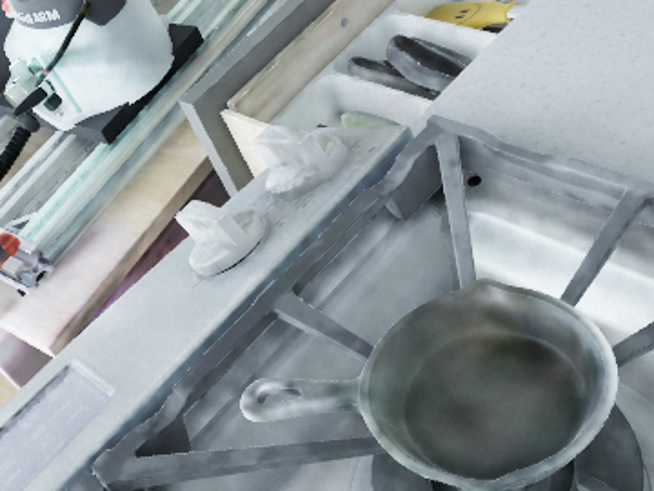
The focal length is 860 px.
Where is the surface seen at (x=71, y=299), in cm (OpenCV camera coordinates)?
(-24.5, 5.1, 80.3)

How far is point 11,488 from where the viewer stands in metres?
0.46

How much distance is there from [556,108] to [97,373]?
318mm

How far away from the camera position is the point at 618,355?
37.5cm

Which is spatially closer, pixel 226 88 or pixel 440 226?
pixel 440 226

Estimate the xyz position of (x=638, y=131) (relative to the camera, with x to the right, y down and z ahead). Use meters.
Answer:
(0.171, -0.063, 0.514)

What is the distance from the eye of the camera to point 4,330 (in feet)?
2.76

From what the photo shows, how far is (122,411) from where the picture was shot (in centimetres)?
44.4

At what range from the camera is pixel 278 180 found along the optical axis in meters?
0.54

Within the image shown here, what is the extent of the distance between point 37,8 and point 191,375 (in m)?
0.53

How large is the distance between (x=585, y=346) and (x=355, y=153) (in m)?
0.21

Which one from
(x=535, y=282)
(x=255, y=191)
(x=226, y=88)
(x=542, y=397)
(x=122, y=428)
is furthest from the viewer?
(x=226, y=88)

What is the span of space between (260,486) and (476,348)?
0.15 metres

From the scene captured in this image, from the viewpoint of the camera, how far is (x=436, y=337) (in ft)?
1.29

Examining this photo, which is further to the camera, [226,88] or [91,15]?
[91,15]

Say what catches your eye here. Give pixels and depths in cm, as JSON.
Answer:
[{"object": "open utensil drawer", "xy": [244, 95], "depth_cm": 77.5}, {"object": "range knob", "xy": [222, 239], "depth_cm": 50.5}, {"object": "small dark pan", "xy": [462, 399], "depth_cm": 37.6}]

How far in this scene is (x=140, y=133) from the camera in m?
0.89

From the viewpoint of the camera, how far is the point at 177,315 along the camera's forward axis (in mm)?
497
